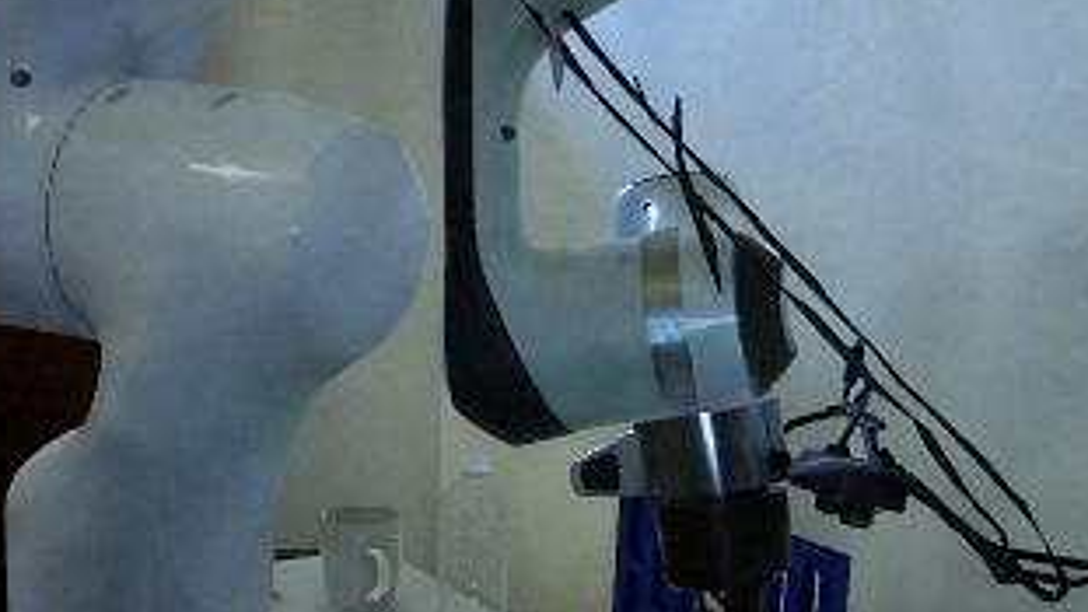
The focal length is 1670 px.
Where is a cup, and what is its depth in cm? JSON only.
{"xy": [351, 536], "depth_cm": 166.2}
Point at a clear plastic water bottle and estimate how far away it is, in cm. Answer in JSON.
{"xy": [463, 592], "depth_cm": 155.9}
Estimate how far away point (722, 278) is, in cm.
83.3
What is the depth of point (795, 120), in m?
1.379
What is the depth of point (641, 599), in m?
1.317
